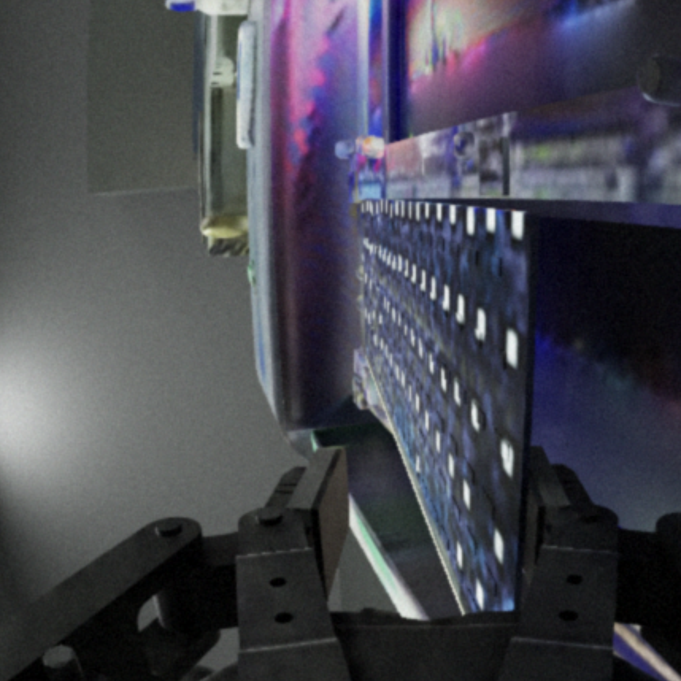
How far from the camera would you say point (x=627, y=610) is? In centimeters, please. Point (x=627, y=610) sits about 10.3 centimeters away.
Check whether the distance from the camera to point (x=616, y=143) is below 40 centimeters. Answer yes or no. Yes
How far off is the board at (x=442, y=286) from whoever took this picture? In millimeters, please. Roughly 199 millimeters.
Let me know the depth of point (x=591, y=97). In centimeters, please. It's roughly 18.8 centimeters from the lens.
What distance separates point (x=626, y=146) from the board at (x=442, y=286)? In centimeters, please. About 7.1 centimeters.
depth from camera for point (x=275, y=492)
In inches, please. 5.6 inches.
